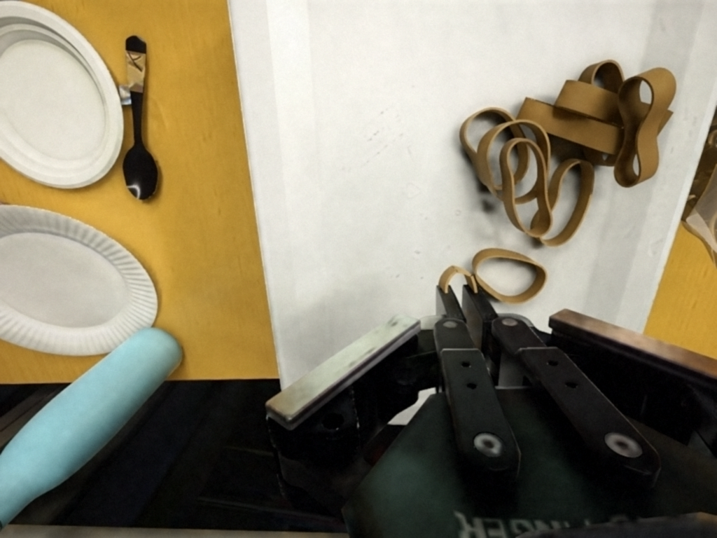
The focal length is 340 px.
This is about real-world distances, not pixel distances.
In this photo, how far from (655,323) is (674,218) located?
27.4cm

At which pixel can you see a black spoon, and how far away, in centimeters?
(139, 178), 38.6 centimeters

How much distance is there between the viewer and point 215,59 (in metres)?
0.341

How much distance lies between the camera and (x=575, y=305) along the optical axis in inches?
9.57

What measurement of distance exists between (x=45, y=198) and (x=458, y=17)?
18.99 inches

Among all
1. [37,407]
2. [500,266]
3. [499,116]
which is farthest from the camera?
[37,407]

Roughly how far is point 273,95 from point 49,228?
33.9 cm

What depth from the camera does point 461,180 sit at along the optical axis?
0.714 ft

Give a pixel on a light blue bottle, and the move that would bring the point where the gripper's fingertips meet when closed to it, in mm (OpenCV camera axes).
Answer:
(127, 377), offset (-304, 103, 212)

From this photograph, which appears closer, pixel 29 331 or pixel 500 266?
pixel 500 266

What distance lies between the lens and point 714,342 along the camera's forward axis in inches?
16.28

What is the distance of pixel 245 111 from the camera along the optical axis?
0.206 metres

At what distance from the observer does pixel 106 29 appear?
1.108 feet

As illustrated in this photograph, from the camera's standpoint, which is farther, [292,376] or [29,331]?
[29,331]

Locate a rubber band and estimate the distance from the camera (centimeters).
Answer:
[608, 112], 17.9 centimeters

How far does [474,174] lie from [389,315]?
4.50 inches

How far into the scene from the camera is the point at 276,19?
0.618 feet

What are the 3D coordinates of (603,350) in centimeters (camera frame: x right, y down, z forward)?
(7.4, 2.5, 10.4)

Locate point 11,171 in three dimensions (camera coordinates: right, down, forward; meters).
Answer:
(-0.403, -0.113, 0.398)

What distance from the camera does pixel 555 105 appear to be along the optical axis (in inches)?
7.24
